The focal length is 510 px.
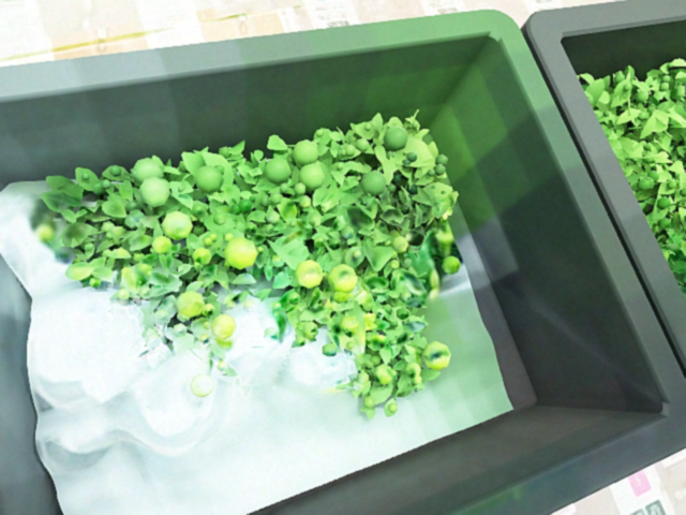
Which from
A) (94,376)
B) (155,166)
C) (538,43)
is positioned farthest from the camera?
(538,43)

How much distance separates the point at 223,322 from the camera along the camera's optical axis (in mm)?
246

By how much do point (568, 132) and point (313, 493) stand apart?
24.2 cm

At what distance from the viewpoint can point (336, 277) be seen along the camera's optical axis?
26.5 centimetres

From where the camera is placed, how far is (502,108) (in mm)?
295

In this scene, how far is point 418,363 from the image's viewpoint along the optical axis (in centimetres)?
27.4

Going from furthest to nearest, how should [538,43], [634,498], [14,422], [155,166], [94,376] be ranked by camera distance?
[634,498]
[538,43]
[155,166]
[94,376]
[14,422]

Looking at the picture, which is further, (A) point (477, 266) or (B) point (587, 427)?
(A) point (477, 266)

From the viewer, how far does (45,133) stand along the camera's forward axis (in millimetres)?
239

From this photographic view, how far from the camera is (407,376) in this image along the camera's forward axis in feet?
0.864

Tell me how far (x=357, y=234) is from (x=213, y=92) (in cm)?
10.7

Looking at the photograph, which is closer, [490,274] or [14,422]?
[14,422]

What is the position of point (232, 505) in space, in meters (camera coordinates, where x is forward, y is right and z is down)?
(0.262, -0.057, 0.128)

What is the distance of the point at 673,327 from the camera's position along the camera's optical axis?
10.12 inches

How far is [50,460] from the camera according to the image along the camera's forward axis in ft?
0.732

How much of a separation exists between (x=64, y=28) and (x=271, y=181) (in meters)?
0.185

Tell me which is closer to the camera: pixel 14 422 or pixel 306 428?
pixel 14 422

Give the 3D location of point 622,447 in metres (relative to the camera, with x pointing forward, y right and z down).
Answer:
(0.228, 0.126, 0.086)

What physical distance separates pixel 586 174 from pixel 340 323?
0.505 feet

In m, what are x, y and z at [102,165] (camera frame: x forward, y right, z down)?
(0.274, -0.131, -0.050)

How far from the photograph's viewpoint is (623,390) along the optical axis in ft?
0.855

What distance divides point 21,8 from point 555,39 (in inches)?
13.36

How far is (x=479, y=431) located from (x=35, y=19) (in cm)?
38.3
